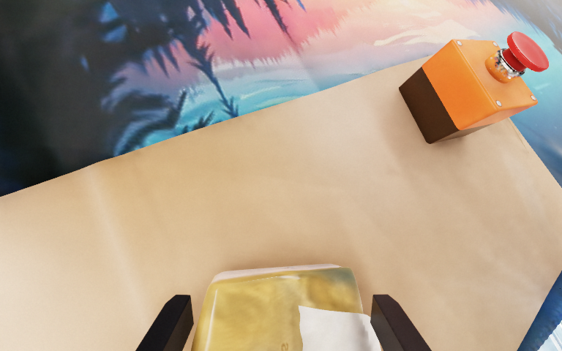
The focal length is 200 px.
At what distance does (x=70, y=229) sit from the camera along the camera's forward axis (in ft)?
0.37

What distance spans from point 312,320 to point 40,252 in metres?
0.14

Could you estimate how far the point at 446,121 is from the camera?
0.20 metres

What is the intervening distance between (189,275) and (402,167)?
20.3 cm

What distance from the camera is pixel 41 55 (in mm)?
153

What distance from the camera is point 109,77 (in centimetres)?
16.2

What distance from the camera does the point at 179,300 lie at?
0.09 m

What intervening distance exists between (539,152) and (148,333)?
0.48 m

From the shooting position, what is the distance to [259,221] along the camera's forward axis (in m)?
0.14

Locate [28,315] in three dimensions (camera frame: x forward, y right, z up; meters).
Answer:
(0.099, -0.125, -0.069)

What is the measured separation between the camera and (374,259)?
15.8 centimetres

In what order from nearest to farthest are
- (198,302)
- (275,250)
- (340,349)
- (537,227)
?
1. (340,349)
2. (198,302)
3. (275,250)
4. (537,227)

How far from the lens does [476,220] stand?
0.20 m

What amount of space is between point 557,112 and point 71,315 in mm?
641

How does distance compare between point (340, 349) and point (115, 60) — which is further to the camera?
point (115, 60)

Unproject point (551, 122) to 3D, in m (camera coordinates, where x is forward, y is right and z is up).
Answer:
(0.319, 0.433, 0.085)

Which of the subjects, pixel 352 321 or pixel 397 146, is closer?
pixel 352 321
